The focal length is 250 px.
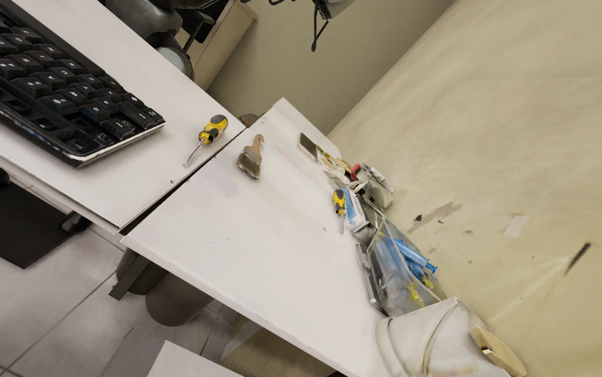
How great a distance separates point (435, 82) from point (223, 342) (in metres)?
1.355

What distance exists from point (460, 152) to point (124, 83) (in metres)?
0.673

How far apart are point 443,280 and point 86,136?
49.6 cm

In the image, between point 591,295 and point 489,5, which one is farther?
point 489,5

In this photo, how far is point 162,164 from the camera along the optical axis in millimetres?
263

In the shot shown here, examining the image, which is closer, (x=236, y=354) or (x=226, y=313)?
(x=236, y=354)

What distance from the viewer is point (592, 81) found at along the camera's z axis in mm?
449

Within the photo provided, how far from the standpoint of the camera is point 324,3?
1.399ft

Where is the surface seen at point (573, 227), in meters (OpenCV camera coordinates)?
(0.346, 0.050, 0.318)

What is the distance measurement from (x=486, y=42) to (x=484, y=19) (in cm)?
31.3

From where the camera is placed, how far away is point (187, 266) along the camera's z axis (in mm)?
198

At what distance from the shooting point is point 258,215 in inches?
12.78

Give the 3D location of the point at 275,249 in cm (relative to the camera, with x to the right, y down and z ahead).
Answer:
(-3.1, 7.4, 29.9)

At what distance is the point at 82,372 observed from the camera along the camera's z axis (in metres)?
0.607

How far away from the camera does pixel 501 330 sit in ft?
0.989

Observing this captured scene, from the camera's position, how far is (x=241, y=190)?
1.114ft

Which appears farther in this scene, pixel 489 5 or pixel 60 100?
pixel 489 5
